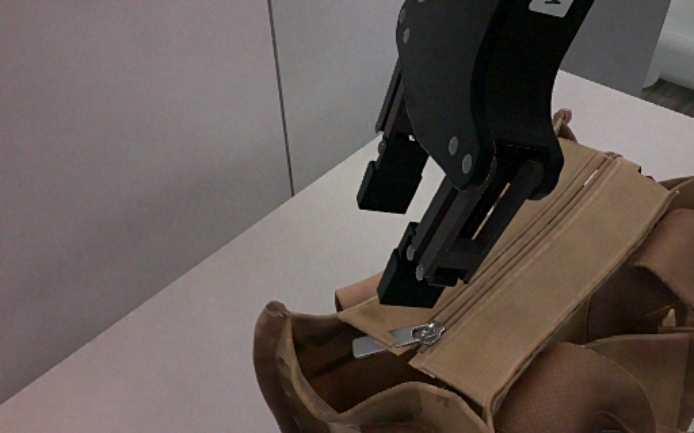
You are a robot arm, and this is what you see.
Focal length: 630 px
distance from the spot at (461, 379) to the spot at (334, 130) (millimeters) ... 448
range to the spot at (334, 130) (millimeters) ... 657
distance from camera to the spot at (405, 168) (millimeters) ... 231
direct distance the spot at (460, 33)–the spot at (607, 20) (millimeters) ... 901
the spot at (561, 272) camera distance (millimeters) ... 287
d(the spot at (561, 272), the spot at (405, 168)) (millimeters) ... 103
